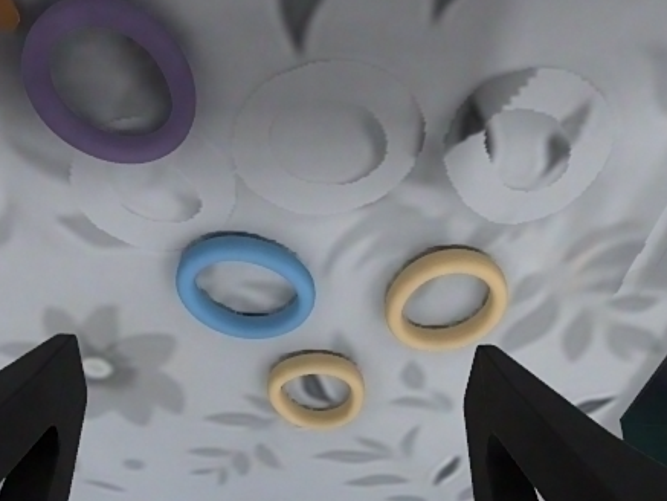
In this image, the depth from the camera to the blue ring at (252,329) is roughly 21.7 cm.
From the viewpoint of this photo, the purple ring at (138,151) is 16.8 cm away.
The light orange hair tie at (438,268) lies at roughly 19.8 cm from the camera.
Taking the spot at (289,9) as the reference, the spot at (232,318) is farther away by 6.5 cm.
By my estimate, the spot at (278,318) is 21.7 cm from the camera.
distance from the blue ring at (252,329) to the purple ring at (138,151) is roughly 7.2 cm
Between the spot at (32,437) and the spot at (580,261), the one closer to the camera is the spot at (32,437).
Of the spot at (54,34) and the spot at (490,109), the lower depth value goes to the spot at (54,34).
